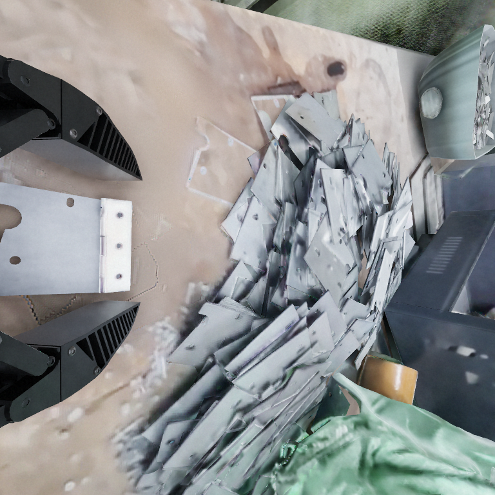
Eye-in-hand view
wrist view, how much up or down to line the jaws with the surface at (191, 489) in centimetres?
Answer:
down 18.2 centimeters
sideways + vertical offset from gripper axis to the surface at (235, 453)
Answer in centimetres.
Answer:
right 6.2 centimeters / down 16.5 centimeters
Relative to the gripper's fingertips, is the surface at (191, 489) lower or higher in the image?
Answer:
lower
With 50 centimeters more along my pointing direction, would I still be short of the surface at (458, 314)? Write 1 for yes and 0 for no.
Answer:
0
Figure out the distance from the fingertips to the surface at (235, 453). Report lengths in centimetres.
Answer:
18.0 centimeters
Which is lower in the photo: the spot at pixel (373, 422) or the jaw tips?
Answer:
the spot at pixel (373, 422)
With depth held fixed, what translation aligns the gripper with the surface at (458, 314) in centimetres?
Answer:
right 32.4 centimeters / down 9.7 centimeters
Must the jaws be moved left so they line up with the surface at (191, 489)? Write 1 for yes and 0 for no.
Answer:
0
